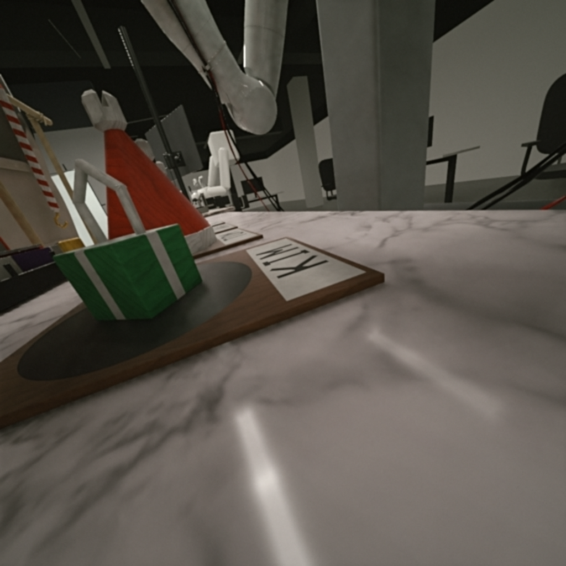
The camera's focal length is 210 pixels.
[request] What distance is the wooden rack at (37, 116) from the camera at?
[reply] 54.3 cm
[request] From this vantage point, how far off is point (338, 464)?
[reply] 3.4 cm
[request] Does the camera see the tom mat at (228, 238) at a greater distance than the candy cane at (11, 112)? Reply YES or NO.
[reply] NO
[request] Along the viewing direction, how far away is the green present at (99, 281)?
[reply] 8.7 cm
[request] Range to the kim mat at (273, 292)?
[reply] 8.8 cm
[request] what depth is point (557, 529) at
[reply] 2.4 cm
